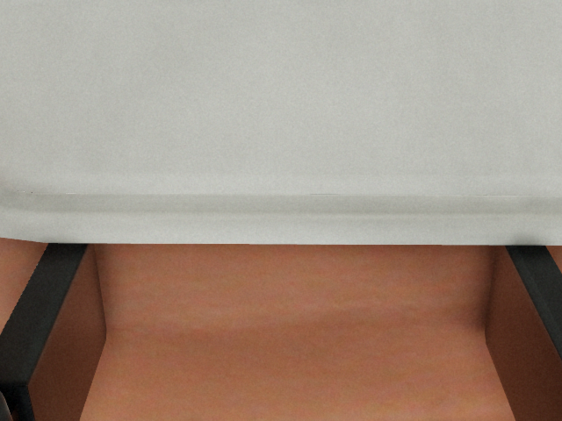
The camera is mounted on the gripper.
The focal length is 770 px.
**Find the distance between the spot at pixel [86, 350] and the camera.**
0.125 m

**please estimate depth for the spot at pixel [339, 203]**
0.120 m

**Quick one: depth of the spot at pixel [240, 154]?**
0.113 m

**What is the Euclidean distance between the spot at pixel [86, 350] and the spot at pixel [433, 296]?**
0.060 m

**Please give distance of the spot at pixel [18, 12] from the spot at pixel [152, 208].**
0.035 m

